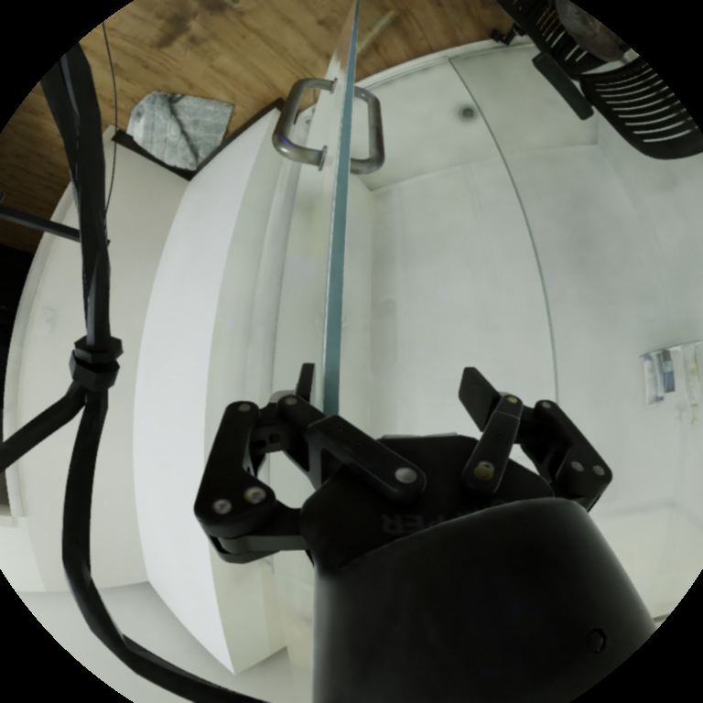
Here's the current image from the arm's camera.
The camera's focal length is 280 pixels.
Tell me the distance from the camera to the glass shower door at (322, 304). I need it in centimeters. A rough figure will do. Answer: Approx. 16 centimetres
At what distance from the camera does the grey mat at (188, 121) appear (centimeters)? A rough figure will do. Answer: Approx. 99 centimetres
What's the distance to pixel (256, 576) from the camera position (centimeters)? A rough figure will do. Answer: Approx. 70 centimetres
depth from camera for pixel (63, 343)
I need it in centimeters. A rough figure will do. Answer: Approx. 79 centimetres
please estimate depth for pixel (286, 417)
I need it in centimeters. A rough figure will do. Answer: Approx. 11 centimetres
Depth reading at pixel (191, 528) (centimeters)? A rough figure will do. Answer: Approx. 65 centimetres
If I'm looking through this camera, how far away is pixel (263, 348) (centimeters)? A rough figure will do. Answer: Approx. 88 centimetres
Find the real distance, not the image one, between the glass shower door at (322, 304) and the grey mat at (188, 121). I need it in centimeters. A rough figure will do. Answer: Approx. 170 centimetres
